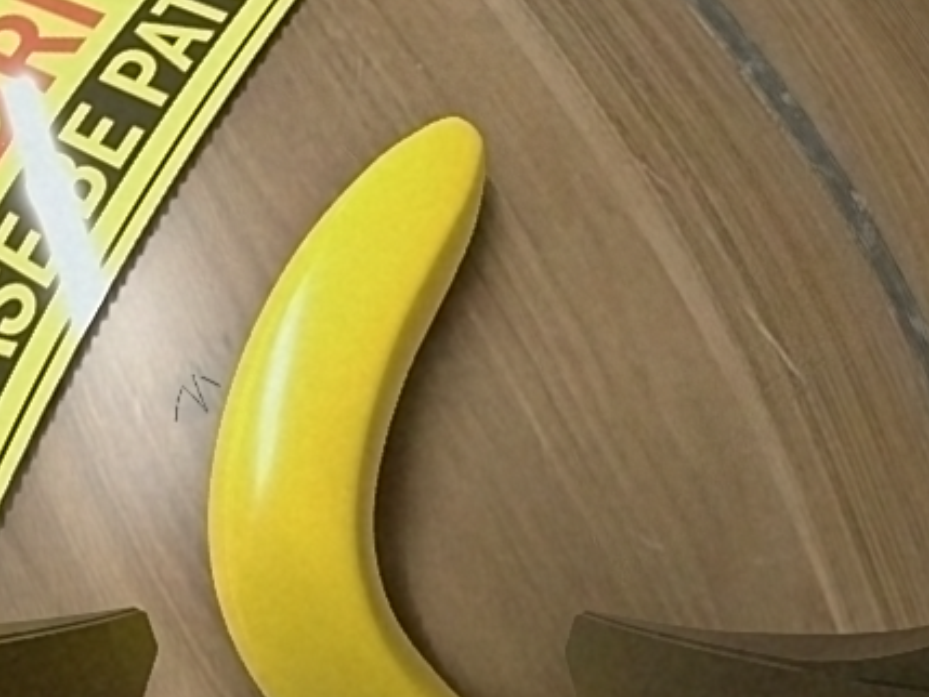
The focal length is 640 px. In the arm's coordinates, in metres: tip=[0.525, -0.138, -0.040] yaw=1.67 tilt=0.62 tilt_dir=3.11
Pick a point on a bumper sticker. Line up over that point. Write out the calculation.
Bumper sticker: at (59, 141)
Where the gripper would land: (355, 625)
Error right in the image ≈ -0.080 m
Error up in the image ≈ 0.113 m
Image right, in the arm's axes = (cos(yaw), sin(yaw)) = (cos(1.67), sin(1.67)) = (-0.099, 0.995)
Image up, in the arm's axes = (-sin(yaw), cos(yaw)) = (-0.995, -0.099)
Move = error right × image right + error up × image up = -0.080 × (-0.099, 0.995) + 0.113 × (-0.995, -0.099) = (-0.105, -0.091) m
Target = tip + move = (0.525, -0.138) + (-0.105, -0.091) = (0.420, -0.229) m
Length of the move = √((-0.105)² + (-0.091)²) = 0.139 m
Lined up already (within 0.02 m)? 0.139 ≥ 0.02, so no
